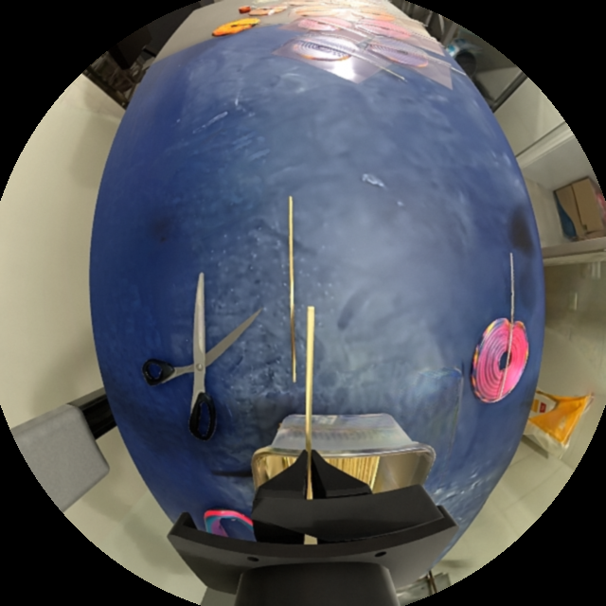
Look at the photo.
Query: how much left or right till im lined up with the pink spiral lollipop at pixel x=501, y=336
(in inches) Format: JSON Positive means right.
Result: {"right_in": 11.8}
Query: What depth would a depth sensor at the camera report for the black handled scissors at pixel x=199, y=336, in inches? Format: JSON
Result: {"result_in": 10.5}
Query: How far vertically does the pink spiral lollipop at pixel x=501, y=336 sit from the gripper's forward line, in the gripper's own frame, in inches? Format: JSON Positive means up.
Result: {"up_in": 2.5}
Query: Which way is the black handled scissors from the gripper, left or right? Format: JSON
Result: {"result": "left"}
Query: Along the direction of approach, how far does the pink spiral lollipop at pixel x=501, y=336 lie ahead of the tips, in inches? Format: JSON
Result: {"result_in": 4.1}
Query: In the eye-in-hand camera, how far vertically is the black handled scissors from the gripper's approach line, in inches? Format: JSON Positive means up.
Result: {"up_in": 2.8}
